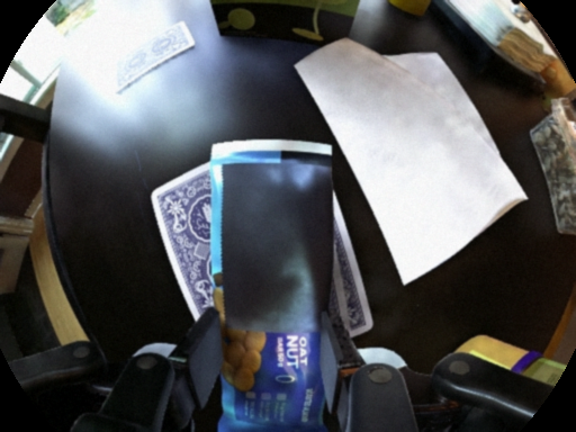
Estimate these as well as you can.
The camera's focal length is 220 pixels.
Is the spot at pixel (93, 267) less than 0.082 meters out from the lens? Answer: No
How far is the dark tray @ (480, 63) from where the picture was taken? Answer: 0.137 meters
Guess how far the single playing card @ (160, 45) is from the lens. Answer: 0.141 meters
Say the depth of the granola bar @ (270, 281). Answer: 0.073 meters
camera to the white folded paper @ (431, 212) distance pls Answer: 0.122 meters
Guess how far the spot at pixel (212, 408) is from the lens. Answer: 0.104 meters
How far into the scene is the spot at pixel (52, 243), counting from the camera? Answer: 0.137 meters
